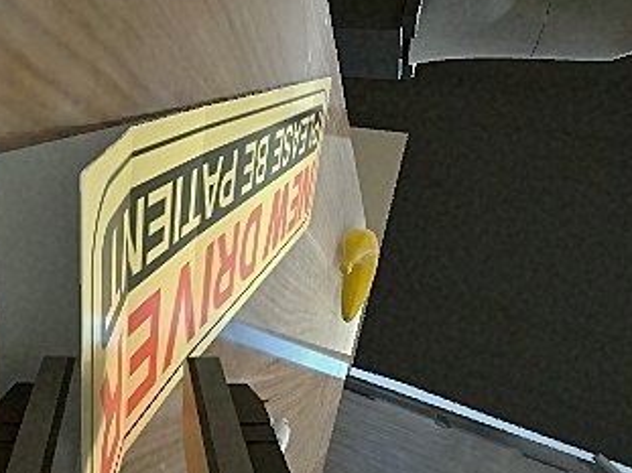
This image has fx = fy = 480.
Q1. What's the distance from my viewpoint to the surface at 122,151 in mm? Digits only.
A1. 94

Q2. Camera distance of the yellow banana at pixel 354,246 in mm? Digits only.
A2. 555

Q3. distance camera the surface at 183,65
Answer in mm. Digits only.
A3. 132

Q4. In this picture, how far from the camera is the surface at 281,45 in mm? Digits only.
A4. 217

Q5. Tell me how far into the scene the surface at 218,228 sits, measured from the camera. Answer in mm. Digits only.
A5. 178

Q6. Tell me whether the surface at 171,285 is closer to the camera than the surface at 238,273.
A6. yes

